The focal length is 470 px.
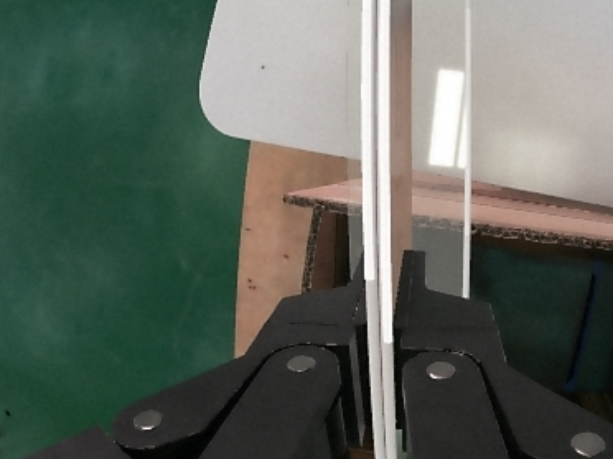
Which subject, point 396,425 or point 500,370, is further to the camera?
point 396,425

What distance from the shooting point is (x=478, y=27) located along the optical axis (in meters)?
0.406

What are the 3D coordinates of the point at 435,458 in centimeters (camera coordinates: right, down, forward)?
(1.2, 2.4, 4.4)

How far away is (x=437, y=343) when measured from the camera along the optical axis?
65 mm

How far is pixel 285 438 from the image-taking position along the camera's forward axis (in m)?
0.049

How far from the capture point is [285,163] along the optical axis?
3.558ft

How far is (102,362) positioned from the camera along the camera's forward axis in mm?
1644

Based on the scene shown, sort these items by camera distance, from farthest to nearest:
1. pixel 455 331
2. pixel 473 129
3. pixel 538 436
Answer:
1. pixel 473 129
2. pixel 455 331
3. pixel 538 436

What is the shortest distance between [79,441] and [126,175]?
1.534 metres

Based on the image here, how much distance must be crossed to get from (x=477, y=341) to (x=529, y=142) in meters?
0.403

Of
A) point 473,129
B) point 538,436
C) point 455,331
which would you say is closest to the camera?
point 538,436

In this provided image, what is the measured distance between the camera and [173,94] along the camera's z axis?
4.461ft

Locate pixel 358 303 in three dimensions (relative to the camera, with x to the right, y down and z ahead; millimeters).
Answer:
(8, 12, 79)

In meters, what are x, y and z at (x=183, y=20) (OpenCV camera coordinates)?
(-0.401, -0.612, 1.318)

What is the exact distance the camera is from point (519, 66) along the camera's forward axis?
0.398m

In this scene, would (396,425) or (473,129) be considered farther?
(473,129)

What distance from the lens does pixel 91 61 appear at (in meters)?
1.466

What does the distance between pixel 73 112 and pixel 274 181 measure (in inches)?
36.15

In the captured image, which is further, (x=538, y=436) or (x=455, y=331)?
(x=455, y=331)

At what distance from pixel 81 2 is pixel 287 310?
5.924 feet

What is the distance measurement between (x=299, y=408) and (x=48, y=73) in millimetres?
1886

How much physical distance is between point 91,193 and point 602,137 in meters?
1.544

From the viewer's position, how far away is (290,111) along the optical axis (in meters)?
0.484
